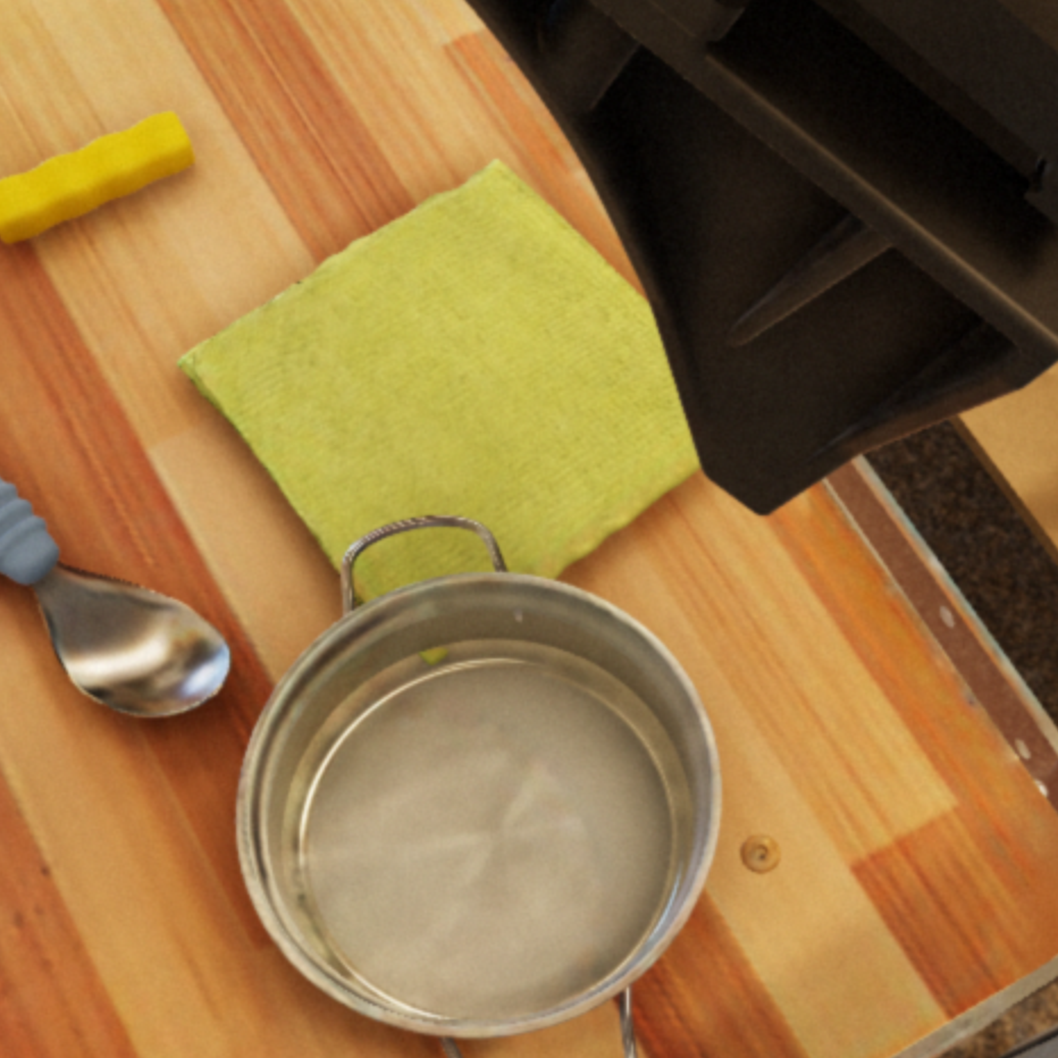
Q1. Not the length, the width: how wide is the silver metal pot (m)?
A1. Close to 0.097 m.

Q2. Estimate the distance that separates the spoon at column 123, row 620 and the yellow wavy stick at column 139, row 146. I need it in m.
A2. About 0.126 m, straight-line.

